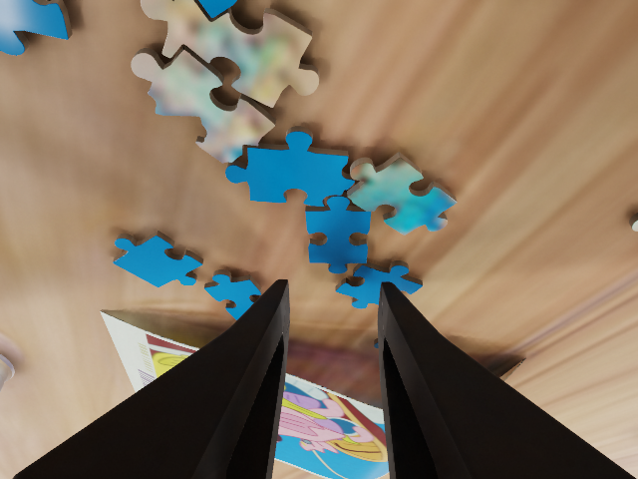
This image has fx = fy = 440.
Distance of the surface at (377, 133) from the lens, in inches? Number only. 3.4
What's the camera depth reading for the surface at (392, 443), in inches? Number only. 3.7
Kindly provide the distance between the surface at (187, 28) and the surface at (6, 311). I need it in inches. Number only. 5.1
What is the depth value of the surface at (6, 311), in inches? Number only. 5.8
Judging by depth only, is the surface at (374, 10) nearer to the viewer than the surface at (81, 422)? Yes.
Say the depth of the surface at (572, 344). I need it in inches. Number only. 6.0
